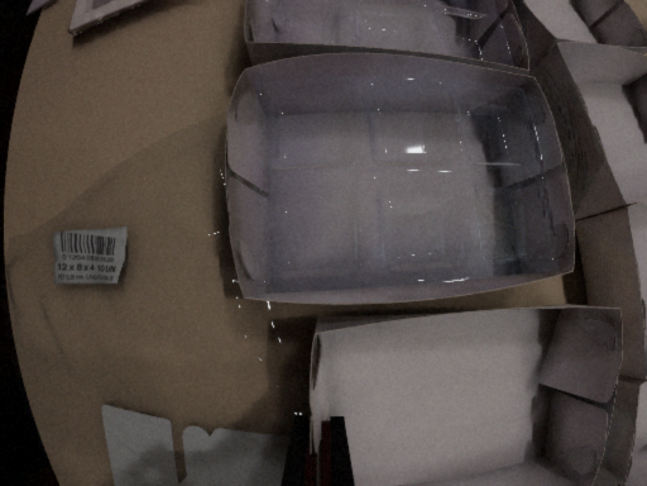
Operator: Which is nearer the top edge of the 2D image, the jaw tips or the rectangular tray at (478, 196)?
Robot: the rectangular tray at (478, 196)
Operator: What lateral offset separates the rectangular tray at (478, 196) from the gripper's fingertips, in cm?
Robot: right by 6.5
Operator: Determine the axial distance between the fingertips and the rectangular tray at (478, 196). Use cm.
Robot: 5.0
